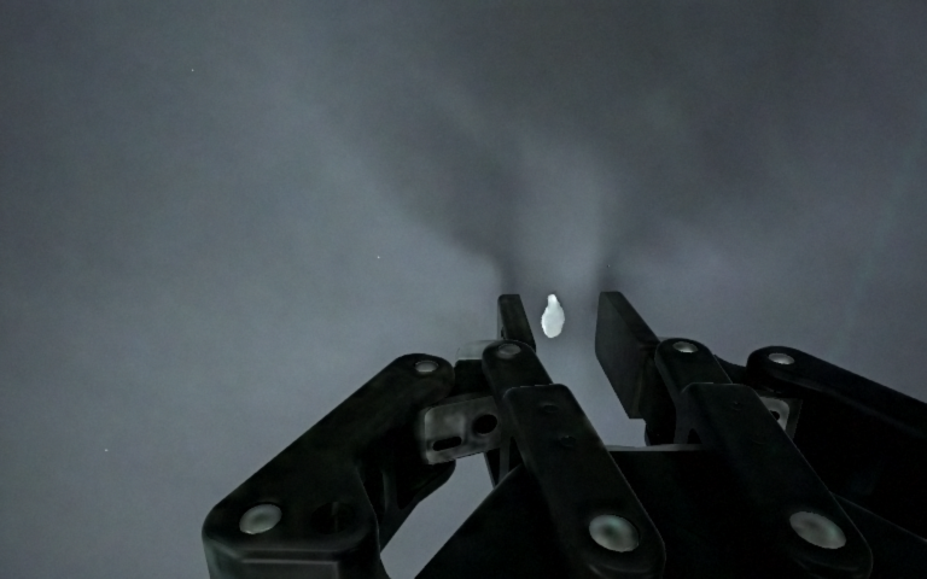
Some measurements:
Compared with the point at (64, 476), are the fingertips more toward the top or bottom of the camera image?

top

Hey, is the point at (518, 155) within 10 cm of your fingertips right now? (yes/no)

yes

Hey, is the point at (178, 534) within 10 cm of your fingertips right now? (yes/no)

no

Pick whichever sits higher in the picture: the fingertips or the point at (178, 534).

the fingertips

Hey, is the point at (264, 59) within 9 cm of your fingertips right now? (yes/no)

no

